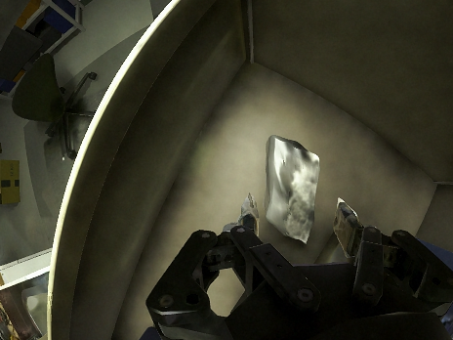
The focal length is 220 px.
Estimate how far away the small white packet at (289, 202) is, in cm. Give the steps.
Real size ≈ 7.9 cm
Endpoints: (288, 236), (293, 140)
Size in pixels = √((293 − 288)² + (236 − 140)²) = 96 px
Distance = focal length × real size / size in pixels = 220 × 7.9 / 96 = 18.1 cm
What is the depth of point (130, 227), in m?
0.196
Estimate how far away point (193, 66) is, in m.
0.153
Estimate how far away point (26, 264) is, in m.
0.654
